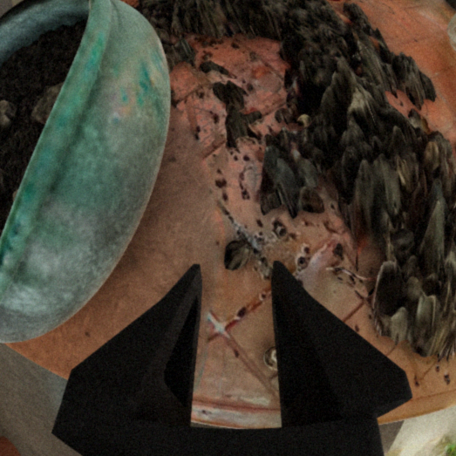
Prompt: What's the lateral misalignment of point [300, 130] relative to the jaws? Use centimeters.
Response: Right 4 cm

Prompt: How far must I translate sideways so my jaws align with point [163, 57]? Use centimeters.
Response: Left 4 cm

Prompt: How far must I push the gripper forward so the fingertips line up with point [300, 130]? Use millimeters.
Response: 82 mm

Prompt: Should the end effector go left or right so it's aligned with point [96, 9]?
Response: Left

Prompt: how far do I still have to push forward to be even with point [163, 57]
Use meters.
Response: 0.05 m

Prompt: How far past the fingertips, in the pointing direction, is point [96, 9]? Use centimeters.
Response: 2 cm

